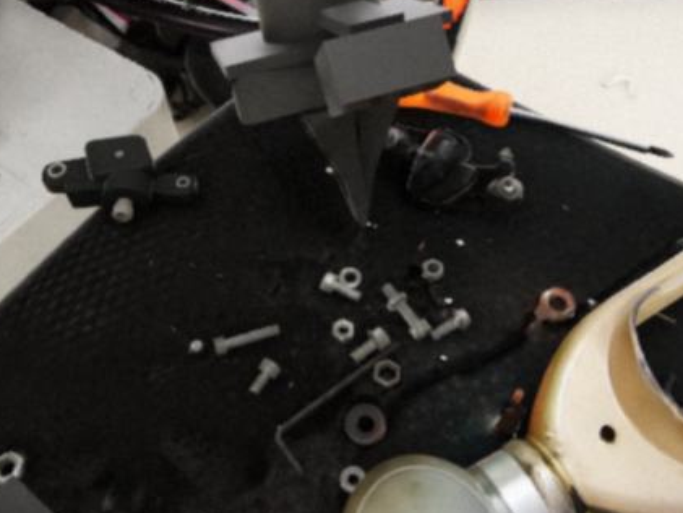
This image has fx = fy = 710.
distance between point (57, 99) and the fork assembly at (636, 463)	68.7 centimeters.
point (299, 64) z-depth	29.8 centimeters.
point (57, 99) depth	76.2 centimeters.
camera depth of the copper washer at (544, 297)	37.2 centimeters.
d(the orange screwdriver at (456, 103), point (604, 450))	23.3 centimeters.
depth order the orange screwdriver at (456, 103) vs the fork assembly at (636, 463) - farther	The orange screwdriver.
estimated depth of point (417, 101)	44.5 centimeters.
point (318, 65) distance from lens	25.1 centimeters.
